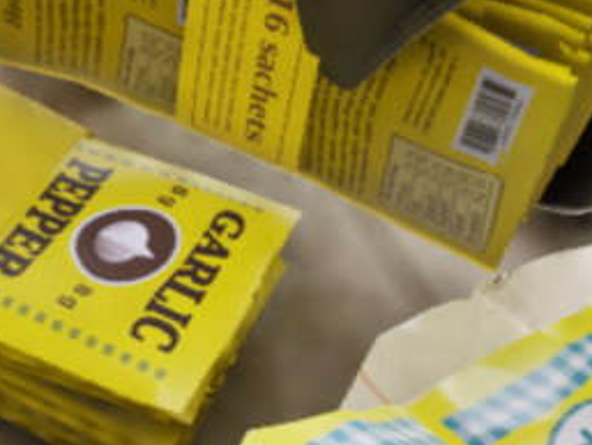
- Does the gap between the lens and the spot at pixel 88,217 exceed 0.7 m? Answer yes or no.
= no
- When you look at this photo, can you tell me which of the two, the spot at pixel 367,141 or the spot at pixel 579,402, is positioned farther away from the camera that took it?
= spot at pixel 367,141
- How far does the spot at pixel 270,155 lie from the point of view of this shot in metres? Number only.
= 0.315
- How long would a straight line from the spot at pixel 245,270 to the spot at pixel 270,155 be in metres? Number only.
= 0.035
